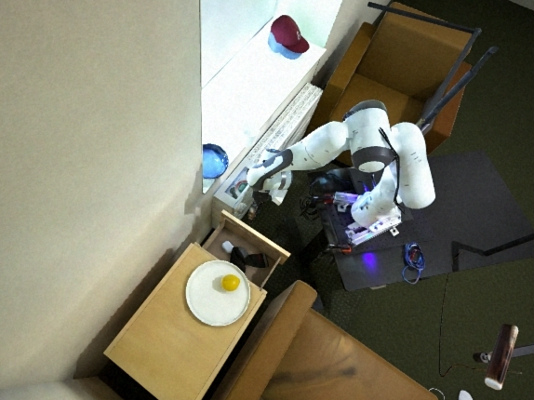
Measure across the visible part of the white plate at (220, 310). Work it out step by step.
Physical size ≈ 26.2 cm
Edge pixels: (218, 260), (218, 325)
Size in pixels = 325 − 260 = 65 px
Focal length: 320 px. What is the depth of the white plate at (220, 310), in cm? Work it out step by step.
Distance from the camera = focal length × physical size ÷ size in pixels = 320 × 26.2 ÷ 65 = 129.0 cm
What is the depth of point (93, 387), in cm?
148.4
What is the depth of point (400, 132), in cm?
90.3
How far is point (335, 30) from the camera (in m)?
1.926
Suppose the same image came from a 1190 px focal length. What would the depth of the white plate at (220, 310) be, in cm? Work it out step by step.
Distance from the camera = focal length × physical size ÷ size in pixels = 1190 × 26.2 ÷ 65 = 479.7 cm
